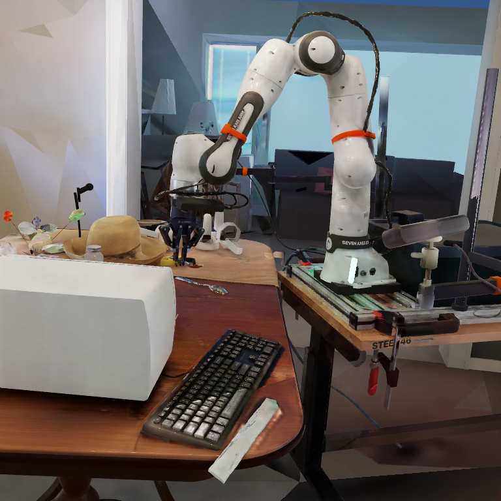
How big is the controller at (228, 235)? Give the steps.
Actual size ≈ 10.3 cm
Opposite edges: (227, 222), (230, 249)
Size in the image = √((230 − 227)² + (249 − 222)²) = 27 px
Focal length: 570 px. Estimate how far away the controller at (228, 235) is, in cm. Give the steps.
Depth = focal length × actual size / size in the image = 570 × 10.3 / 27 = 217.4 cm
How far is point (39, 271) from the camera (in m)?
1.07
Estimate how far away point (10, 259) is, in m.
1.14
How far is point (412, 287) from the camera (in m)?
1.64
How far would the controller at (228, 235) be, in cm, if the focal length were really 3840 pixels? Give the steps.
Depth = focal length × actual size / size in the image = 3840 × 10.3 / 27 = 1464.9 cm
